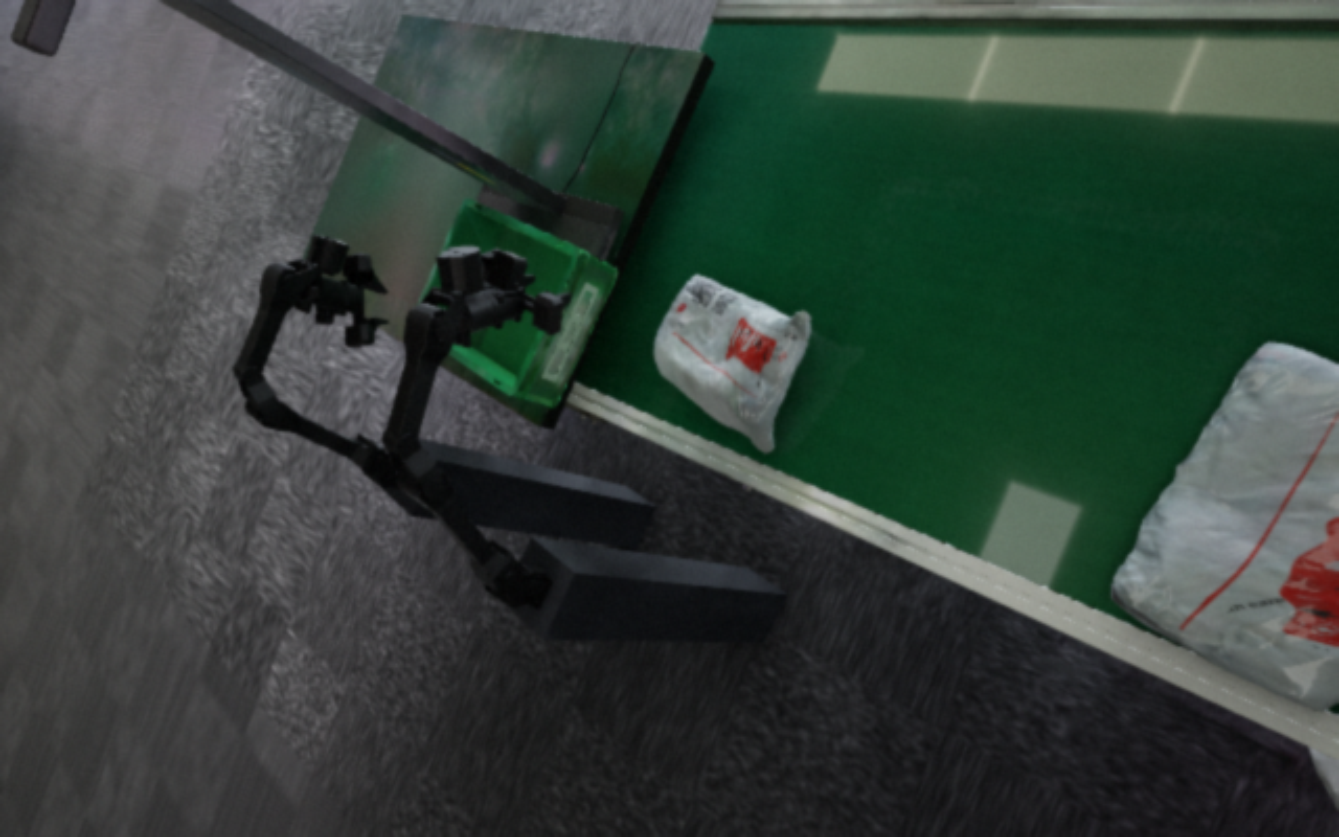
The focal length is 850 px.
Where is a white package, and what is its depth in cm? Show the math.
Position in the image: (714, 329)
Endpoints: (707, 414), (747, 297)
Span in the image = √((747 - 707)² + (414 - 297)²) = 124 px
True span ≈ 21.8 cm
Distance = focal length × true span / span in the image = 850 × 21.8 / 124 = 149.4 cm
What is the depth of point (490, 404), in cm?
303.5
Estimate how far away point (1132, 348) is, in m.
1.149
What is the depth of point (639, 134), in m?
1.704
